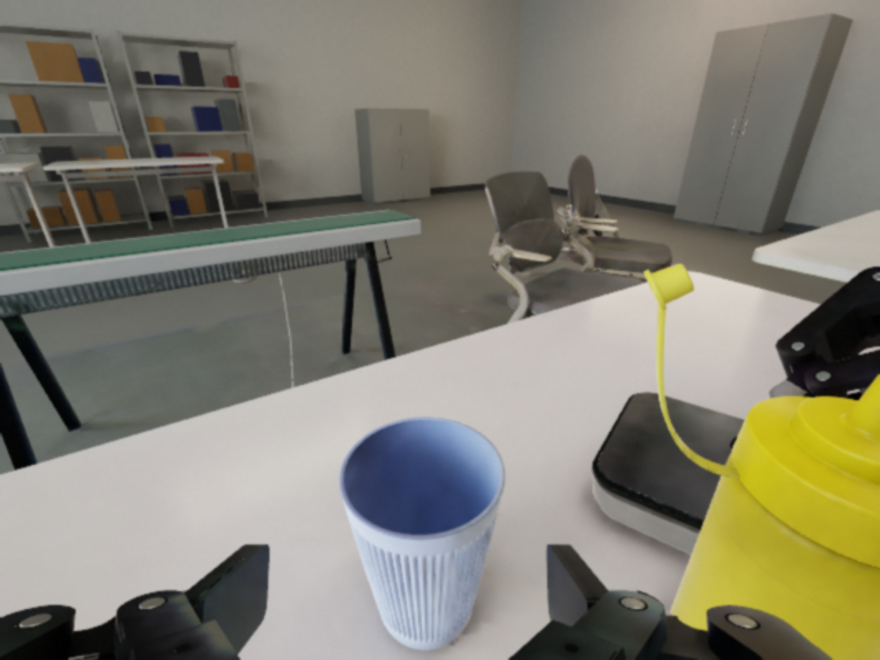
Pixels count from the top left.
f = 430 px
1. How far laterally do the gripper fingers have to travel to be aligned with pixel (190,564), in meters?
0.155m to the left
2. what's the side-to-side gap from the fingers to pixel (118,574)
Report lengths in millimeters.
198mm to the left
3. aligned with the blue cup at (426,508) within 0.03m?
yep
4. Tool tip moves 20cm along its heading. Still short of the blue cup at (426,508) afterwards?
nope
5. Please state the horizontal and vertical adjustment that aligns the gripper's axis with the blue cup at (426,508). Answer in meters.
0.002m to the right, then 0.018m down
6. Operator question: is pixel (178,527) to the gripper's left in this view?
yep
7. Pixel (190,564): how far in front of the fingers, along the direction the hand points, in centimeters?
roughly 14.7cm
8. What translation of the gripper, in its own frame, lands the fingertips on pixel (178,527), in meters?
0.179m to the left, then 0.042m down, then 0.171m forward
